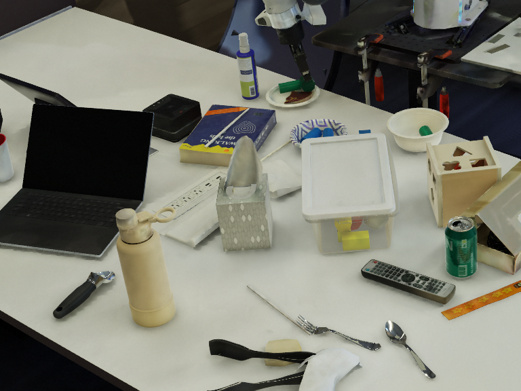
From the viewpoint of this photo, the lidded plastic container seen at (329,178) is 2.35 meters away.
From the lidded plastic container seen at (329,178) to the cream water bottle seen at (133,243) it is 0.51 meters.
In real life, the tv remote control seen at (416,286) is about 0.21 meters long.
